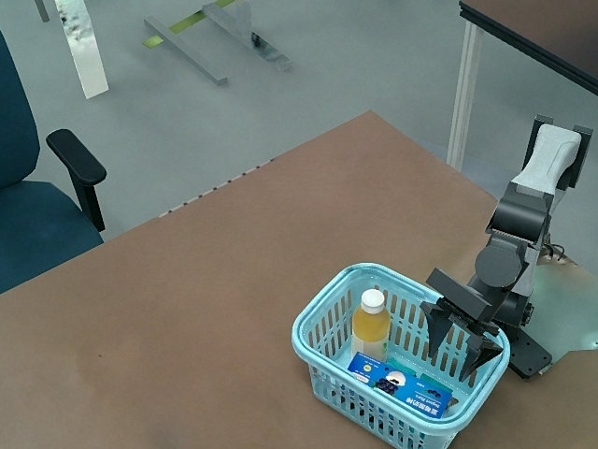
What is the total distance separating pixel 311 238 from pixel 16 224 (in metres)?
0.859

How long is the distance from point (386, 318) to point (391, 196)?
475 mm

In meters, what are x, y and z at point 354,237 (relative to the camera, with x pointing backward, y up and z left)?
(-1.751, -0.027, -0.118)

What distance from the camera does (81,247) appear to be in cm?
208.7

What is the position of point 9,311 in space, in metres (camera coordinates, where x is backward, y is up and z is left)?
(-1.627, -0.174, 0.575)

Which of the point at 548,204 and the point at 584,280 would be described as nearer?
the point at 548,204

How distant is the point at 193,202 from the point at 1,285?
55.4cm

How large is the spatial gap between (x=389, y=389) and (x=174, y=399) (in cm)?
39.2

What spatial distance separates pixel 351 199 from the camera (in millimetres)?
1830

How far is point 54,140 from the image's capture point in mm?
2103

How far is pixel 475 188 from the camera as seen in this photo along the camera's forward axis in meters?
1.847

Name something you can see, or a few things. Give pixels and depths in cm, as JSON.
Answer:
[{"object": "light blue plastic basket", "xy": [438, 430], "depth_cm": 123.3}]

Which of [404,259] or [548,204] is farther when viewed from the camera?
[404,259]

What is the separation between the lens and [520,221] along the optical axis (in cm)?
115.2

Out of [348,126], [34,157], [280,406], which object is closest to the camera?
[280,406]

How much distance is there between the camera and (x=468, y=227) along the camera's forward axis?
1.764 meters

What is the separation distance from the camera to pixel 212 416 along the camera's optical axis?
1455 mm

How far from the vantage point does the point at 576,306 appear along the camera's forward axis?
1.610m
